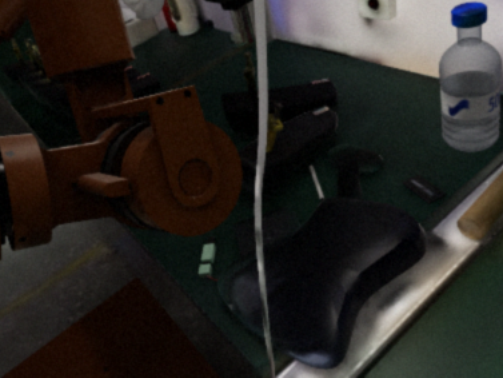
Prompt: how long is the thing, the clear water bottle at pixel [479, 111]
(A) 0.161 m (B) 0.341 m
Response: A

Prompt: How much distance separates the camera from the tan roll at pixel [472, 230]?
(A) 0.083 m (B) 0.467 m (C) 0.147 m (D) 0.262 m
Response: B

Prompt: Between the clear water bottle at pixel [479, 111] and the tan roll at pixel [472, 230], how far is it?
(A) 0.046 m (B) 0.168 m (C) 0.109 m (D) 0.071 m
Response: B

